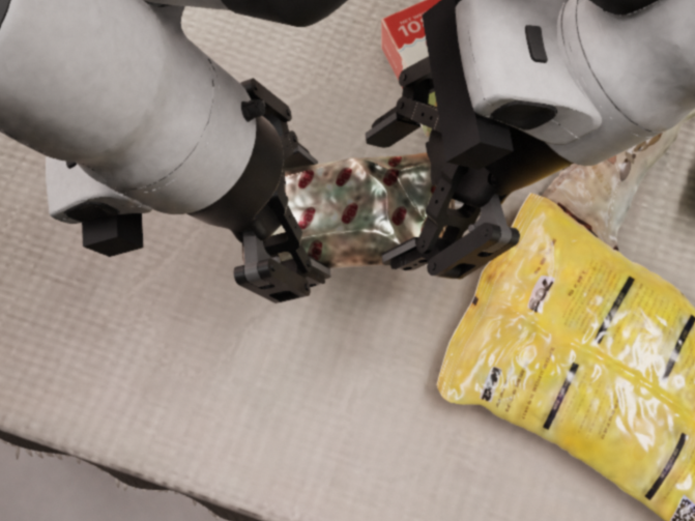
Say the depth of the yellow snack bag seen at (648, 352).
A: 0.648 m
B: 1.192 m
A
From the camera's point of view, is pixel (520, 203) or pixel (485, 149) farther away?
A: pixel (485, 149)
B: pixel (520, 203)
B
Tell me how far into the scene pixel (366, 249) sits, measured from the camera.
A: 0.096 m
B: 0.331 m
C: 0.178 m
D: 0.613 m
D
depth from camera for pixel (216, 495)
A: 1.175 m
B: 0.685 m
C: 2.018 m
D: 0.399 m
B
How far are the yellow snack bag seen at (648, 352) and pixel (485, 149) from each other?
A: 0.280 m
B: 0.540 m
C: 0.075 m
D: 0.145 m
A
I need to know: is pixel (671, 199) over 0.4 m from the camera?
A: Yes
B: No
A
what is distance between pixel (366, 249) and pixel (216, 495)
A: 0.236 m
B: 0.484 m
A
How far back from the lens is pixel (232, 519)?
A: 3.152 m
B: 1.564 m
C: 0.776 m
D: 0.385 m
C
